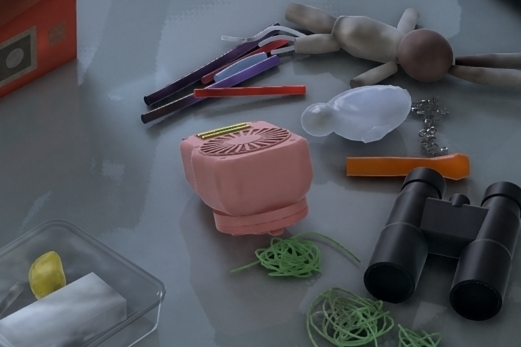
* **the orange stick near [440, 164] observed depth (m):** 1.89
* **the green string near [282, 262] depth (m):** 1.81
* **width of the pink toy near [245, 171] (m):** 0.09
